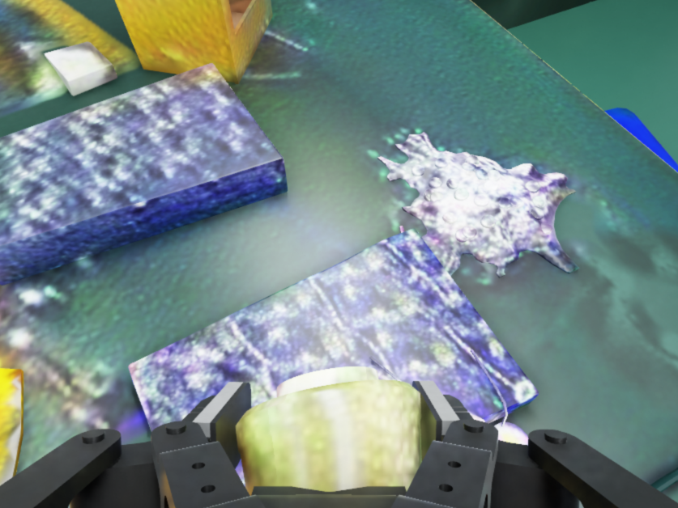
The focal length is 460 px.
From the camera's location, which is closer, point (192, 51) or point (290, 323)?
point (290, 323)

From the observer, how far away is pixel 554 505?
10.6 centimetres

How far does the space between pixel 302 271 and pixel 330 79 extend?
220 mm

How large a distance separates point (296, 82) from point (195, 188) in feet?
0.599

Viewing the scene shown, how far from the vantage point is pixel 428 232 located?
352 millimetres

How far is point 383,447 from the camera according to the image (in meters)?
0.120

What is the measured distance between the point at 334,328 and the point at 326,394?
171 mm

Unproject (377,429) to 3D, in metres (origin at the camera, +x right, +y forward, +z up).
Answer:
(0.010, 0.121, -0.047)

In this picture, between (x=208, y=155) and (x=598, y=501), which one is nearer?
(x=598, y=501)

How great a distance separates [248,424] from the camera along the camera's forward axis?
0.125 meters

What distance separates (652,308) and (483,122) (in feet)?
0.673

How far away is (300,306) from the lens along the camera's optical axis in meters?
0.299

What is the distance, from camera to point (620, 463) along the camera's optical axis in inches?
10.33

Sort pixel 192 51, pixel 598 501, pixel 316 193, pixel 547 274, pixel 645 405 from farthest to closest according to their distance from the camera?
pixel 192 51, pixel 316 193, pixel 547 274, pixel 645 405, pixel 598 501

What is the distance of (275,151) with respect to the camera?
34.9 cm

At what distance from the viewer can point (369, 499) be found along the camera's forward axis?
3.41 inches

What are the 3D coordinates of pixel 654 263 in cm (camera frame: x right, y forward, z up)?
(22.8, 33.8, -0.7)
